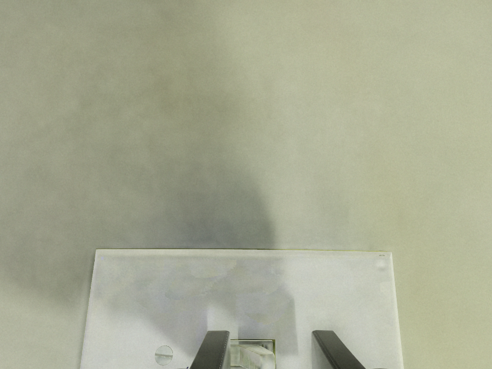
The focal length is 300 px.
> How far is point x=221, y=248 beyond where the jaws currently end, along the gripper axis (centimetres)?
2.1 centimetres
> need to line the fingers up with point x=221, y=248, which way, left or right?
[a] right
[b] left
b
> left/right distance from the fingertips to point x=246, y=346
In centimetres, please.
0.8 centimetres left
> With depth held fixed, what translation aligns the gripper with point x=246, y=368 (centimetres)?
0.8 centimetres left and 0.8 centimetres down
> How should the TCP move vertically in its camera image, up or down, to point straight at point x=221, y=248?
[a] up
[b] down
a
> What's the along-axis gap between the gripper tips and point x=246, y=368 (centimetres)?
1.4 centimetres
